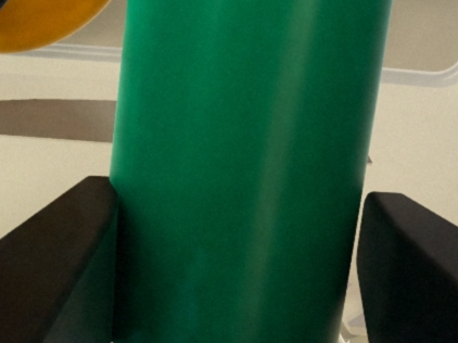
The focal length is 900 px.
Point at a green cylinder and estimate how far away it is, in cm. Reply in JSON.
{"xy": [226, 93], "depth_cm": 8.9}
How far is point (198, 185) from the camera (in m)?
0.091
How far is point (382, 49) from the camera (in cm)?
9.6
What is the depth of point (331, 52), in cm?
8.9
